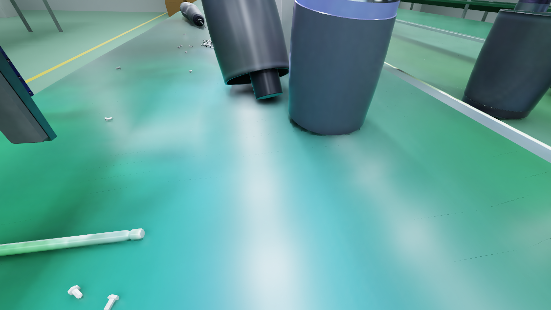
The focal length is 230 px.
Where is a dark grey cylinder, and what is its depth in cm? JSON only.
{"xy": [255, 26], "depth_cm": 20.3}
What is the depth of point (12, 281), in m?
0.09
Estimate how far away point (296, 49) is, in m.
0.16
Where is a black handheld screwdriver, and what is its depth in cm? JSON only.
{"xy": [185, 9], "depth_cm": 66.3}
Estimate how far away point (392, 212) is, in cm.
12.7
